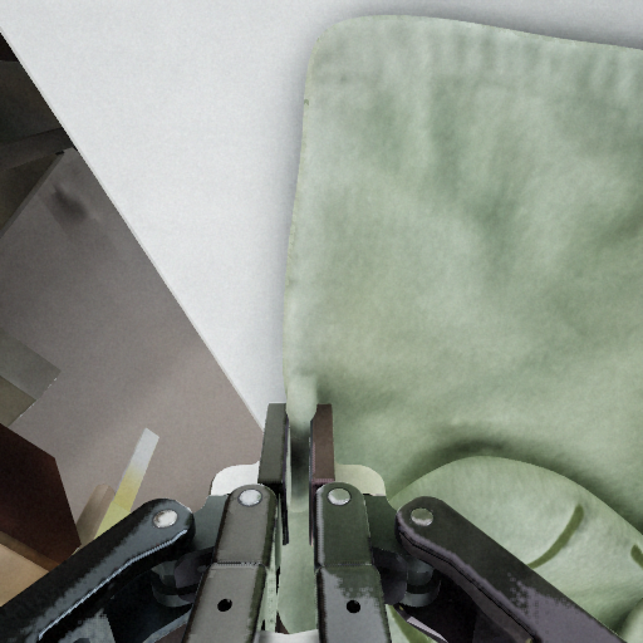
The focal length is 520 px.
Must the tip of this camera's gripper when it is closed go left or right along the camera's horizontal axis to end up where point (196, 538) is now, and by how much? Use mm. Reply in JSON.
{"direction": "left", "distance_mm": 22}

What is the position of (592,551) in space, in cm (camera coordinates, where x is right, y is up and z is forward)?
(8.7, -7.4, 16.8)

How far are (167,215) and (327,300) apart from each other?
5.3 centimetres

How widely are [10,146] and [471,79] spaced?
1.737ft

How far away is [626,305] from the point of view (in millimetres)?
158

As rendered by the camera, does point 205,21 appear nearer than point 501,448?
Yes

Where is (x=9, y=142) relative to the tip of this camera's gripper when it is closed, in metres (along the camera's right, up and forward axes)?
(-0.295, 0.207, 0.340)

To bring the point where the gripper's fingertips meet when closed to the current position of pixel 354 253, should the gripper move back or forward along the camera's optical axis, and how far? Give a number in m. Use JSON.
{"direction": "back", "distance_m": 0.019}

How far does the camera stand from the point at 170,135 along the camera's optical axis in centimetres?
14.3

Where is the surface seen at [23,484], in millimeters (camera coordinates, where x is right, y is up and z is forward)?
(-157, -86, 276)

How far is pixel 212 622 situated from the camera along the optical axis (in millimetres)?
88

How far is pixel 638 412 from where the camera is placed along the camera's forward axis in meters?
0.165

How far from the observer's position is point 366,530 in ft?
0.364

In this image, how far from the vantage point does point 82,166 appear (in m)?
0.873

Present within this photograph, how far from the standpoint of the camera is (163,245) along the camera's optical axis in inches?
6.16

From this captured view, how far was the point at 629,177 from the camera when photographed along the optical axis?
0.448 ft

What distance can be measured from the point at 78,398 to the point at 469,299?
3.567ft

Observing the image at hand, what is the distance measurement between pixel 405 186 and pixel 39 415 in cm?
116.4

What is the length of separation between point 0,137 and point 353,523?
0.538 meters

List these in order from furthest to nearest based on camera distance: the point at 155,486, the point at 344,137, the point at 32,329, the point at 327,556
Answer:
the point at 155,486 → the point at 32,329 → the point at 344,137 → the point at 327,556

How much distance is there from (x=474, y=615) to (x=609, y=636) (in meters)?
0.031

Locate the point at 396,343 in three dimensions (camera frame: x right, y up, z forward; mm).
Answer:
(23, -7, 158)

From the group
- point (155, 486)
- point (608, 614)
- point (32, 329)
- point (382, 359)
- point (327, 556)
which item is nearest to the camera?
point (327, 556)

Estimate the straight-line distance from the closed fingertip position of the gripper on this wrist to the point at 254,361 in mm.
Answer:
28

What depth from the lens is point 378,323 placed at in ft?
0.507

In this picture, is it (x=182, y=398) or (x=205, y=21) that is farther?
(x=182, y=398)

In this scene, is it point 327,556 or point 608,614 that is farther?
point 608,614
